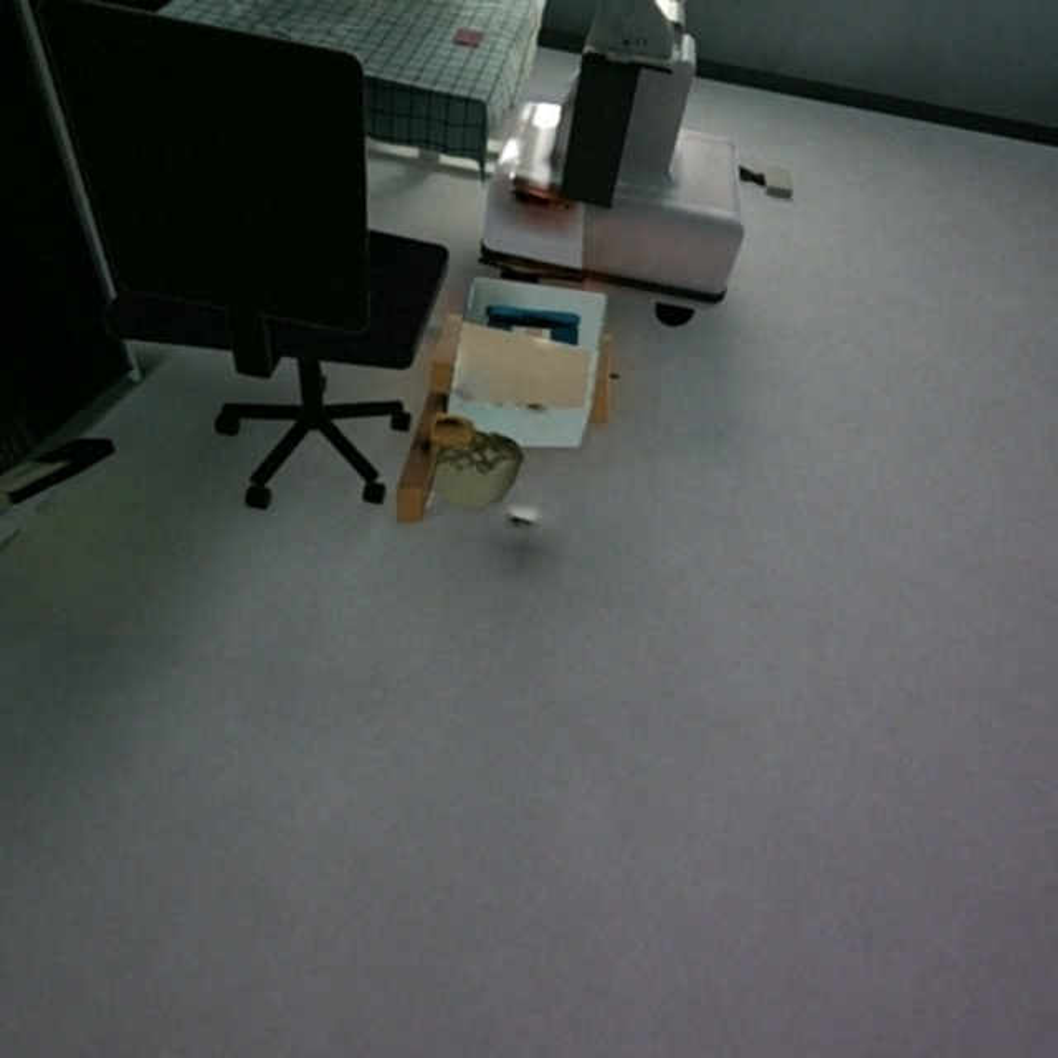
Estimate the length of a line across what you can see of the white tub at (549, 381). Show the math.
True size ≈ 33.0 cm
Opposite edges: (454, 352), (596, 375)
Size in pixels = √((596 − 454)² + (375 − 352)²) = 144 px
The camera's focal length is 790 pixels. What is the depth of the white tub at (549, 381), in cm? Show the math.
Distance from the camera = focal length × true size / size in pixels = 790 × 33.0 / 144 = 181.0 cm
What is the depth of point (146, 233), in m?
1.209
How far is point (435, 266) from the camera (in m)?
1.620
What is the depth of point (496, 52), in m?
1.763
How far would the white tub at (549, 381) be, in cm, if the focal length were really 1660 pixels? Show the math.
Distance from the camera = focal length × true size / size in pixels = 1660 × 33.0 / 144 = 380.4 cm
